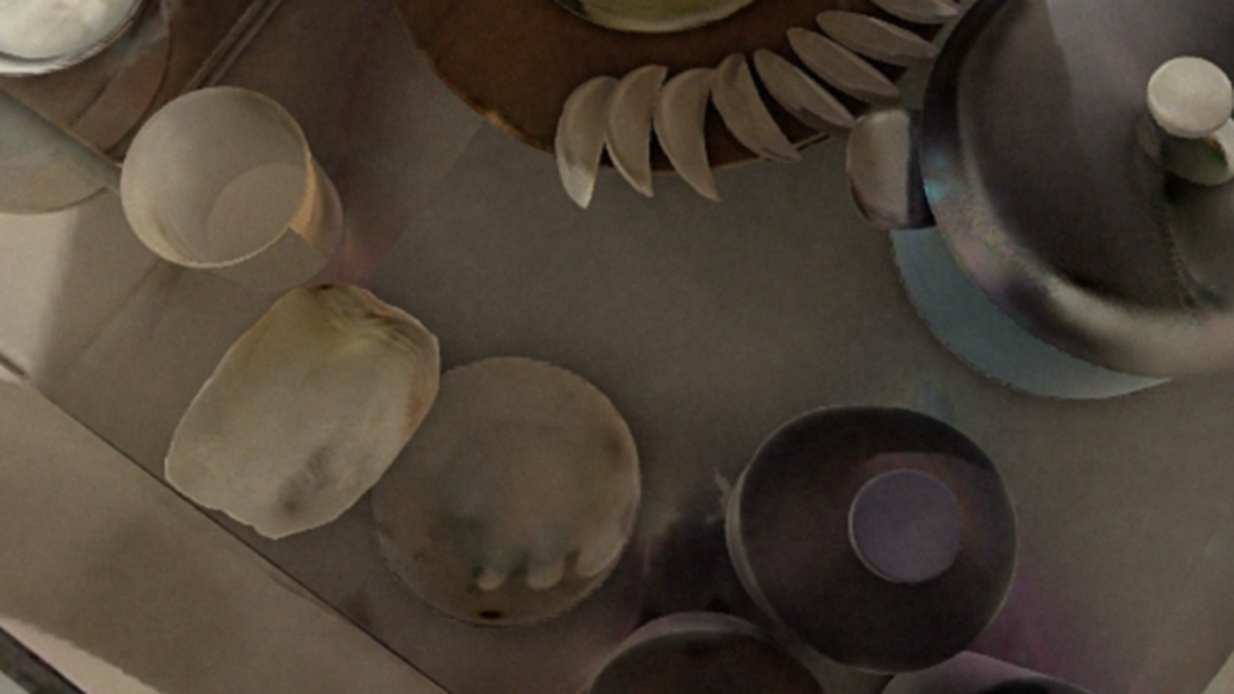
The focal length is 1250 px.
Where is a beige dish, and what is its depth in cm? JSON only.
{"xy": [500, 435], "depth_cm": 84.8}
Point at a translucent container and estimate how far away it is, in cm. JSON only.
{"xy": [196, 172], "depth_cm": 86.2}
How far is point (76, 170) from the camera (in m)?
0.912
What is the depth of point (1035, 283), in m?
0.650
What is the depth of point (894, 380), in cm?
85.6
